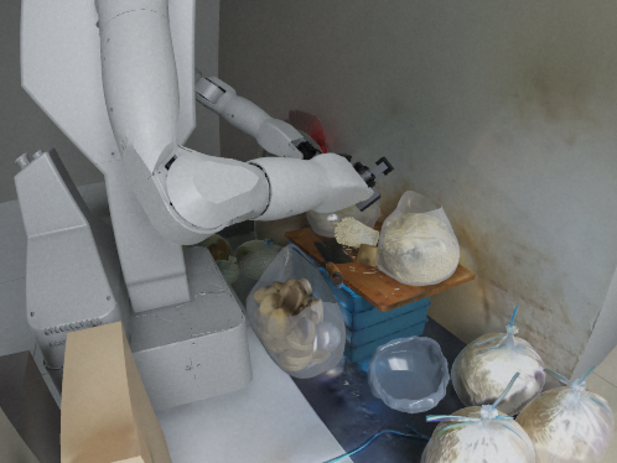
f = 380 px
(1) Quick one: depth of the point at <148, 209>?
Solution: 18.4 inches.
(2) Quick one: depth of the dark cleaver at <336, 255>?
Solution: 44.2 inches.
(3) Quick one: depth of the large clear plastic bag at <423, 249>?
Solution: 34.9 inches.
